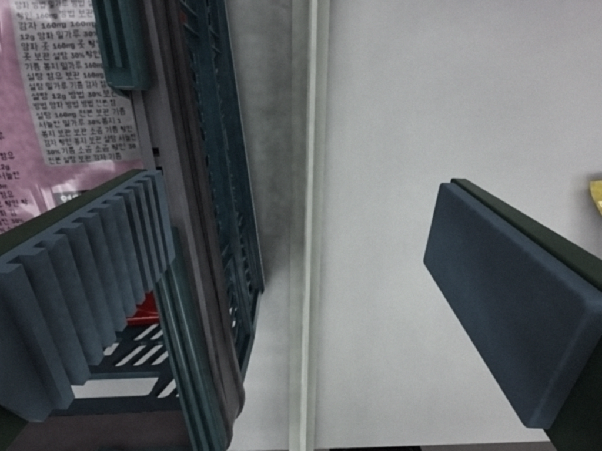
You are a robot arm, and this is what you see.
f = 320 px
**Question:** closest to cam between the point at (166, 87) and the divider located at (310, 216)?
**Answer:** the point at (166, 87)

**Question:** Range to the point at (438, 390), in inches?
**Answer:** around 13.9 inches

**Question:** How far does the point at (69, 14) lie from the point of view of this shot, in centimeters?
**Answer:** around 16.2 centimeters

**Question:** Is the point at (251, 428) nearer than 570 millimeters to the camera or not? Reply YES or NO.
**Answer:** YES

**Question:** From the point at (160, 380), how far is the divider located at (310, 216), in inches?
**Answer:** around 5.8 inches

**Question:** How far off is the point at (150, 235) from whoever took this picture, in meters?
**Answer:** around 0.073 meters

